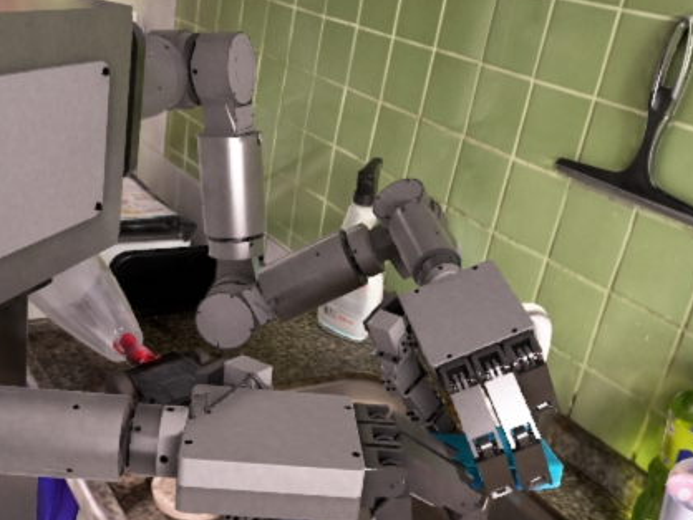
From the viewpoint of this photo, the spot at pixel [440, 467] is 49.5 centimetres away.
The distance between the lens and the black squeegee at pixel [665, 105] is 92.0 centimetres.
The actual distance between the black squeegee at pixel [665, 105] and the spot at pixel [416, 327] is close to 41.5 centimetres.
Taking the spot at pixel [239, 438] as the reference, the spot at pixel [62, 159] is farther away by 20.5 centimetres.
Of the spot at pixel [83, 5] and the spot at pixel [213, 60], the more distant from the viewpoint is the spot at pixel [213, 60].
In this image, the depth of the spot at pixel [416, 327] is roughly 73.1 centimetres.
The spot at pixel [105, 25] has a depth from the camera of 68.4 centimetres.
